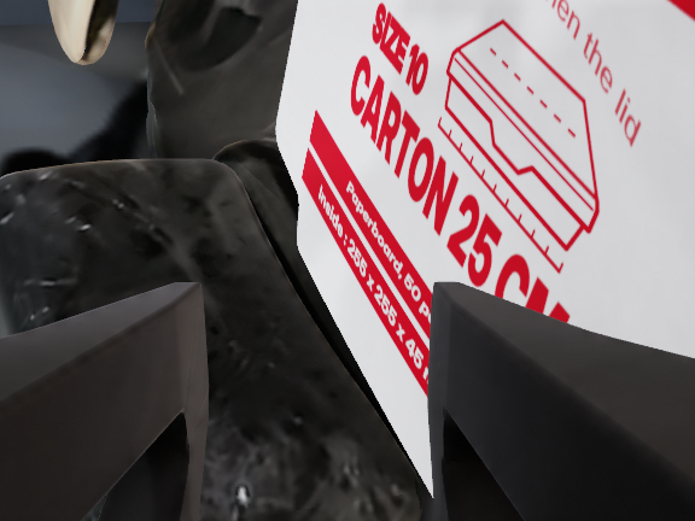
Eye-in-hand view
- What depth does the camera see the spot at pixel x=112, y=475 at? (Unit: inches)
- Roughly 3 in
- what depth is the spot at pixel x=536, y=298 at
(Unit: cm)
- Roughly 38 cm
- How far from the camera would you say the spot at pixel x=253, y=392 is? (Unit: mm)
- Roughly 677 mm
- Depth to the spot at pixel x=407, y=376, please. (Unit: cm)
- Roughly 47 cm
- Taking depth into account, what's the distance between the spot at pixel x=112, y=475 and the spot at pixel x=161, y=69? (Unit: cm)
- Roughly 180 cm
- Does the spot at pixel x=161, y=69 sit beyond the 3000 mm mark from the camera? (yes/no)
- No
